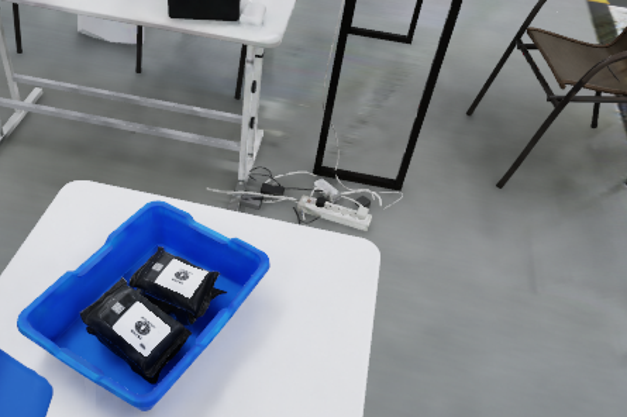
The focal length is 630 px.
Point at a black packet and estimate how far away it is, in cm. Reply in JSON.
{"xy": [124, 314], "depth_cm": 88.4}
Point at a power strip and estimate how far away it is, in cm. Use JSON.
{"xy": [327, 209], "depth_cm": 224.2}
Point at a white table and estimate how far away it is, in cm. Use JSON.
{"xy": [276, 9], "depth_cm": 180.3}
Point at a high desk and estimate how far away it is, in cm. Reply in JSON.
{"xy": [419, 119], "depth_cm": 215.3}
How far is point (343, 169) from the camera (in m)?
2.408
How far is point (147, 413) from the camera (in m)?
0.866
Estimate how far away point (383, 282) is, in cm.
207.7
